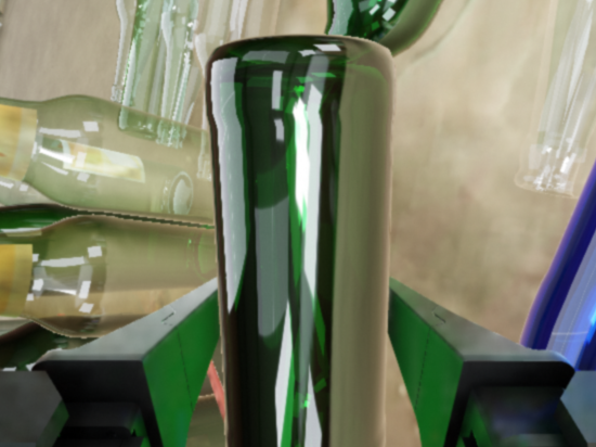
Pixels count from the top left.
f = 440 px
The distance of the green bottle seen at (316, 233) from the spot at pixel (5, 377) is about 0.083m.
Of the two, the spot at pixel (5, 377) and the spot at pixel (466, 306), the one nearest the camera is the spot at pixel (5, 377).
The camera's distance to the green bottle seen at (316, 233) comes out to 0.127m.
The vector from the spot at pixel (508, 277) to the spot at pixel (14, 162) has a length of 0.252m.
